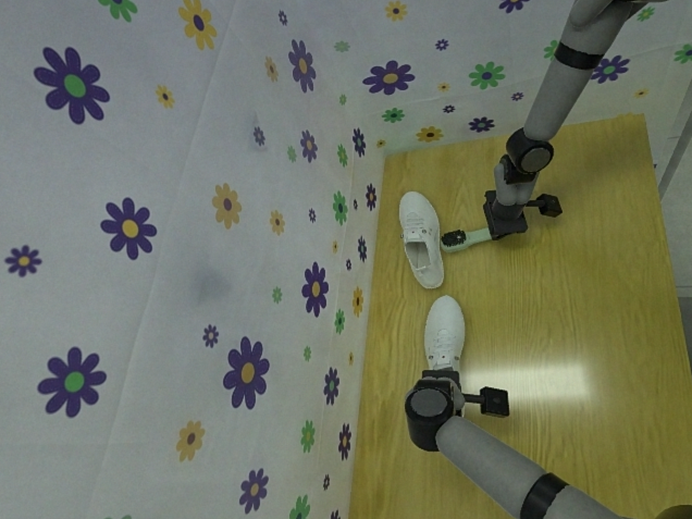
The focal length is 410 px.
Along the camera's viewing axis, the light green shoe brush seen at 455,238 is 92.2 centimetres out.
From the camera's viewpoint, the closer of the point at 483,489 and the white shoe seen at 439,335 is the point at 483,489.
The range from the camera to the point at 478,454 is 46.3 centimetres.
